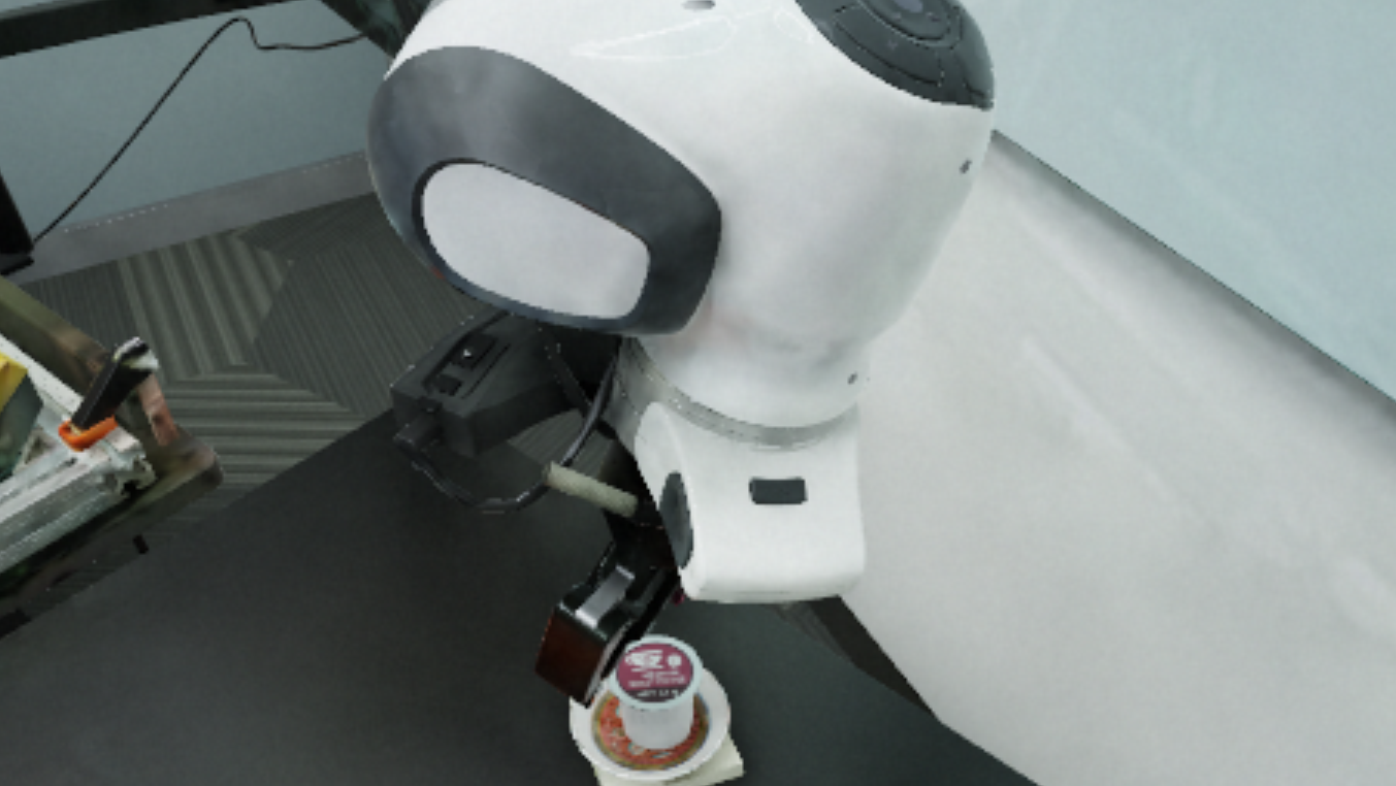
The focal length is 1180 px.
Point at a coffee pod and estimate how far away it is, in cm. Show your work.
Position in the image: (663, 688)
Opposite edges: (654, 638), (654, 748)
Apparent size = 748 - 638 = 110 px
Actual size ≈ 5.9 cm
Depth = focal length · actual size / apparent size = 1180 · 5.9 / 110 = 63.3 cm
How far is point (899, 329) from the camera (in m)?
1.301
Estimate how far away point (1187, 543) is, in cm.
99.9
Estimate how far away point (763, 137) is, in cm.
32.0
